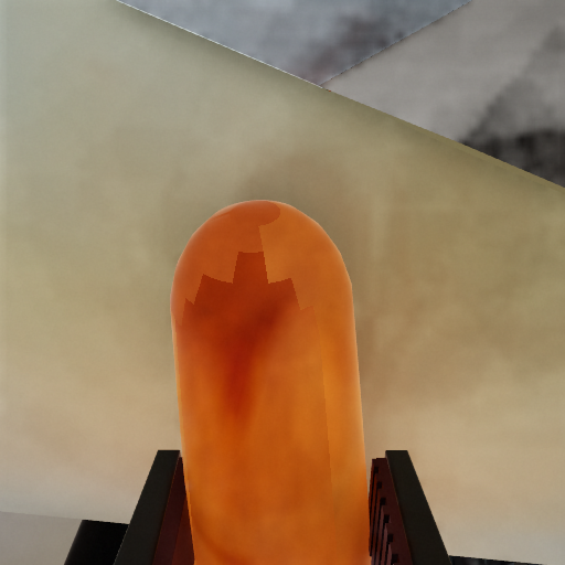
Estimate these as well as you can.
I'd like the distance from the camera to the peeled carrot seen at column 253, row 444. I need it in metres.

roughly 0.083 metres

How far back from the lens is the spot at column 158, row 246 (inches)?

roughly 4.6 inches

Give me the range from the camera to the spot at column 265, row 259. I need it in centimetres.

roughly 7.2 centimetres

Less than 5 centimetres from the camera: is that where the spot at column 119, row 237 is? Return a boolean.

false

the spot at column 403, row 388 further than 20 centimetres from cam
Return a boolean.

false

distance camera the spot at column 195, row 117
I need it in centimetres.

roughly 9.7 centimetres

